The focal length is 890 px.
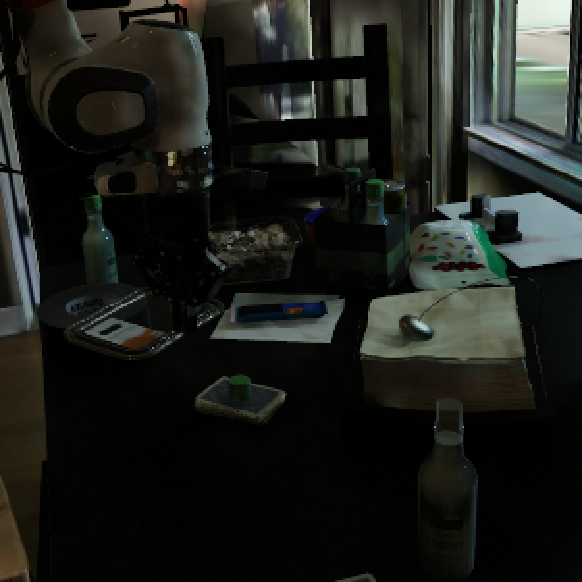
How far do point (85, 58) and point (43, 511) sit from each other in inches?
30.87

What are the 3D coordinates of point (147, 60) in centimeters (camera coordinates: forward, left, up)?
(89.0, 14.6, 23.4)

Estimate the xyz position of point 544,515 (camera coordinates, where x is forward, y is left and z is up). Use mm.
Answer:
(862, -235, -209)

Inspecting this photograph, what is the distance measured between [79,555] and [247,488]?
0.595 ft

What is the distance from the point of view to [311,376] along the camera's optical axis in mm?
1120

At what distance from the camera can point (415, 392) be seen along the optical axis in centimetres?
96.9

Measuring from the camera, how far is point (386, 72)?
1919 millimetres

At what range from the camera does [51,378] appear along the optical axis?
1.141m

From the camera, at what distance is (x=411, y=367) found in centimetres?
96.2

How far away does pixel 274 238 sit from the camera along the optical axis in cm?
145.3

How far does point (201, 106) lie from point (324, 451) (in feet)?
1.283

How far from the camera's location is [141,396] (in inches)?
42.97

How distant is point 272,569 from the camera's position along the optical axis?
0.802 meters

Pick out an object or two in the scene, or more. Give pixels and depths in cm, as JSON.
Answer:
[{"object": "chair", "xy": [284, 132], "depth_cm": 197.5}, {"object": "bottle carrier", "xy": [355, 259], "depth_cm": 132.7}, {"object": "translucent bottle", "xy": [446, 536], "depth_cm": 75.8}, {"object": "cream cloth", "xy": [457, 328], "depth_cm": 102.7}]
